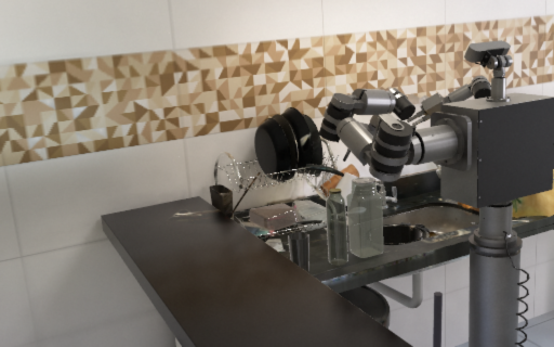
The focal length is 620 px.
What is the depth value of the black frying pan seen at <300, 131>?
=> Around 2.27m
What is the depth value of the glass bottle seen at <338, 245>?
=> Around 2.12m
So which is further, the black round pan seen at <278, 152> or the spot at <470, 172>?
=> The black round pan seen at <278, 152>
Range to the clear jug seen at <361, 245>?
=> Around 2.17m
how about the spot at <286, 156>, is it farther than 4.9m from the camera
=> No
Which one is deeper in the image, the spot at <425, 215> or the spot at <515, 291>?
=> The spot at <425, 215>
